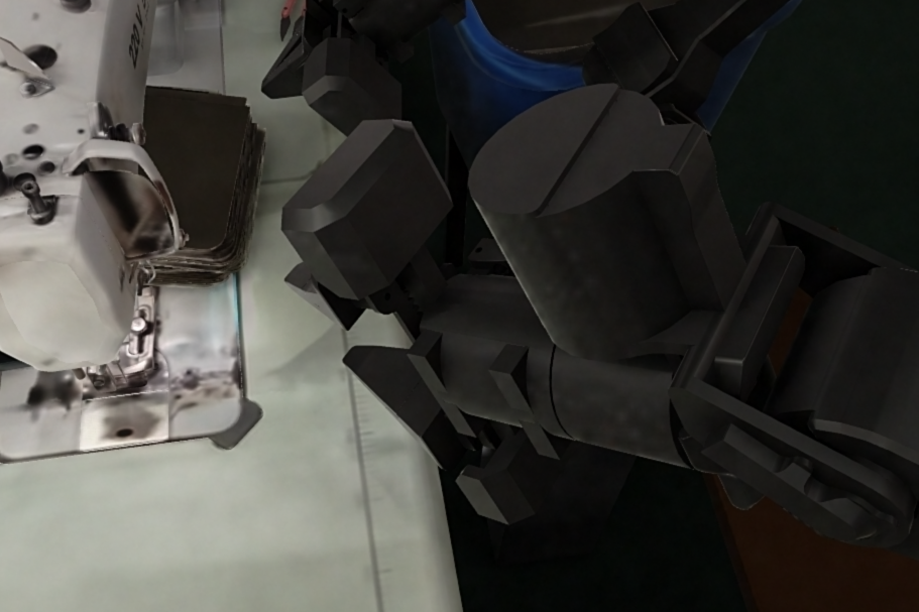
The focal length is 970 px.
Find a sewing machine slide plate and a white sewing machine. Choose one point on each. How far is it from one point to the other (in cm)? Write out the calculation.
Sewing machine slide plate: pixel (121, 417), depth ≈ 69.2 cm
White sewing machine: pixel (47, 262), depth ≈ 51.3 cm
Offset in the image plane ≈ 10.3 cm
Depth offset = 69.2 - 51.3 = 17.9 cm
Straight-line distance = √(offset in the image plane² + depth offset²) = √(10.3² + 17.9²) = 20.7 cm
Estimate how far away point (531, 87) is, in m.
0.922
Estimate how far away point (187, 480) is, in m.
0.667
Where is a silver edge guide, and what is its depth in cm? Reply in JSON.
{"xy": [145, 355], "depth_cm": 71.6}
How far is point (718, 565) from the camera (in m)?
1.388
